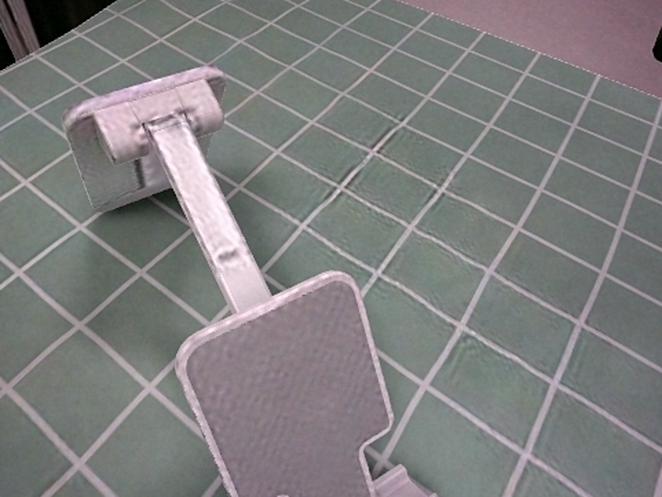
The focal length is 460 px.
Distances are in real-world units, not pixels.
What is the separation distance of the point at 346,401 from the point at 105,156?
5.47 inches

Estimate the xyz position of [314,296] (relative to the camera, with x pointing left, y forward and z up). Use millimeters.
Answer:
(6, 149, -16)

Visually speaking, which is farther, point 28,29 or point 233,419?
point 28,29

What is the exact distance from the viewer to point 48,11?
0.521 m

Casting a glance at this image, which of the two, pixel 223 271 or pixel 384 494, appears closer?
pixel 223 271

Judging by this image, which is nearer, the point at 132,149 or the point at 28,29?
the point at 132,149

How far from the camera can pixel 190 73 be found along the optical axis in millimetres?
169

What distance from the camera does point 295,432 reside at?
15.4 cm

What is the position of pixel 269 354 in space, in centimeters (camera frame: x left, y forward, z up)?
(2.0, 14.4, -3.4)

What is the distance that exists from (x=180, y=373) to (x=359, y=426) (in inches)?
2.81

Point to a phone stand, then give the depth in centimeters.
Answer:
(315, 394), 15.6 centimeters

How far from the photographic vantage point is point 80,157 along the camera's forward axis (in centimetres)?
17.5

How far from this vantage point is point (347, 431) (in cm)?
16.5

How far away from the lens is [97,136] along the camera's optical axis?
0.548ft

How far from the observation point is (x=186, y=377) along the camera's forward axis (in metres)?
0.132

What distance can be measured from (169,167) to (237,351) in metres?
0.071

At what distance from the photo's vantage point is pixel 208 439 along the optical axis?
0.139 m

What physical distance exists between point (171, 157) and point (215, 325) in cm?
6.6
